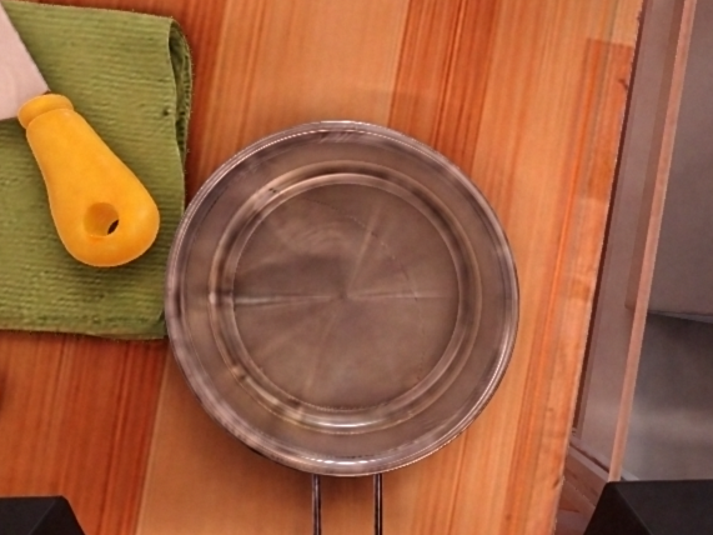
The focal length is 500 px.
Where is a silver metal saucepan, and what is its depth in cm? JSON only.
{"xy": [372, 339], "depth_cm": 16.9}
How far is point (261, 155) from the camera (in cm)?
13.8
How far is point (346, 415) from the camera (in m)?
0.167
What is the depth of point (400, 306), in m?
0.169
